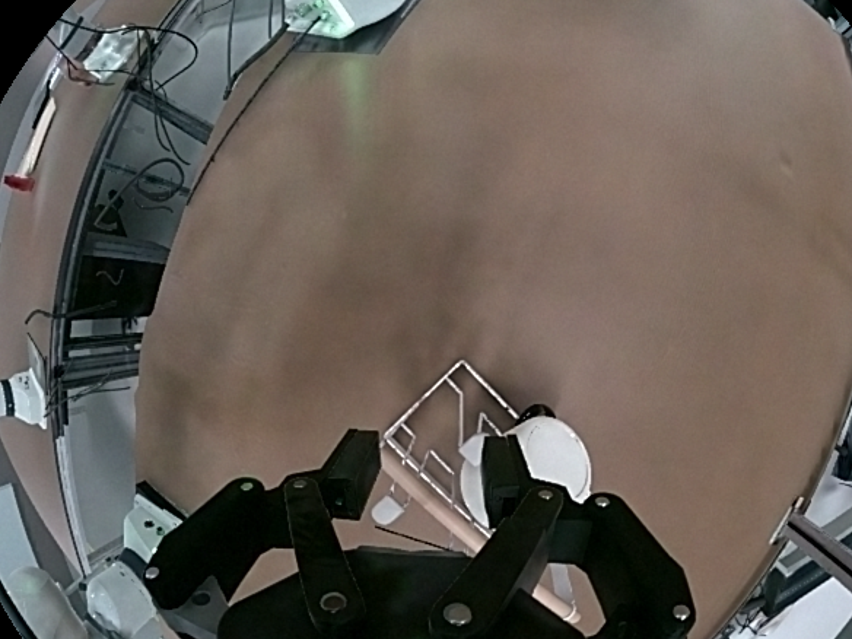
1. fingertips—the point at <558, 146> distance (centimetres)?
38
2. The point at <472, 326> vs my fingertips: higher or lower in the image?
higher
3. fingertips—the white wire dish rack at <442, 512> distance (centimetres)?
10
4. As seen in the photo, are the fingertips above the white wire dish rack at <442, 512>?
yes
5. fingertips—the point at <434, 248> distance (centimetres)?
28
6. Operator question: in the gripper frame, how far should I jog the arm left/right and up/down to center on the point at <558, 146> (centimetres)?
right 13 and up 25
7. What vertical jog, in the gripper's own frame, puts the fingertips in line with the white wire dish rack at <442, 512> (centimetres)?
down 8
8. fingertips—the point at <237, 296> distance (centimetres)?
41
